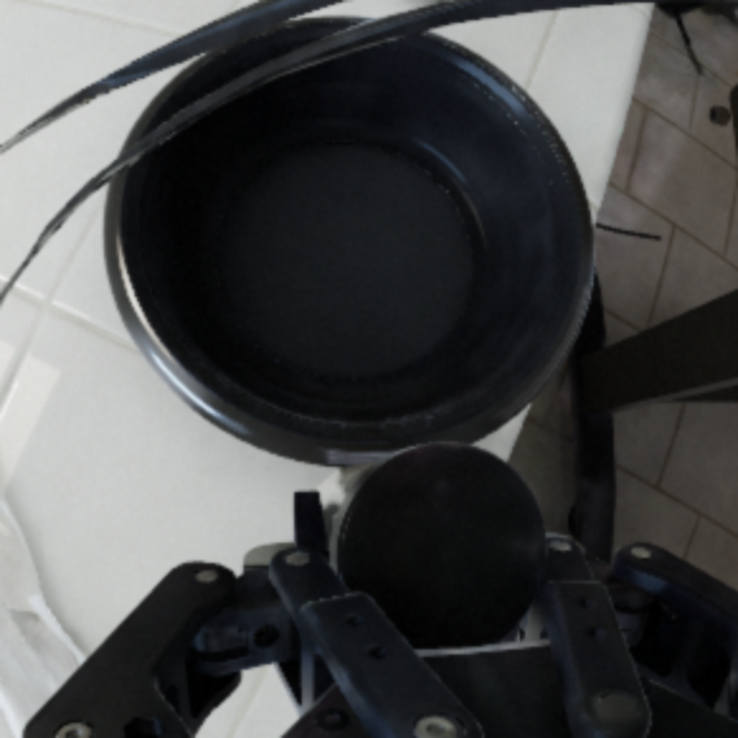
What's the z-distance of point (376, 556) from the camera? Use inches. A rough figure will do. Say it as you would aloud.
four inches
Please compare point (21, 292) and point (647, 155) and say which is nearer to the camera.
point (21, 292)
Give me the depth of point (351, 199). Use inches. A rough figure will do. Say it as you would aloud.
ten inches
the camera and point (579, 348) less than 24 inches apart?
no
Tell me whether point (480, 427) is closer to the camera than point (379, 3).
yes
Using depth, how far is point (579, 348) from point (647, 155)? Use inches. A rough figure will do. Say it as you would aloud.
twenty-five inches
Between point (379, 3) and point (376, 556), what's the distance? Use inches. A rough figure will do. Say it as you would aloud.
eleven inches
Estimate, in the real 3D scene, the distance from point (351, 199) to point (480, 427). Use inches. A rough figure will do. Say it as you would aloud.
five inches
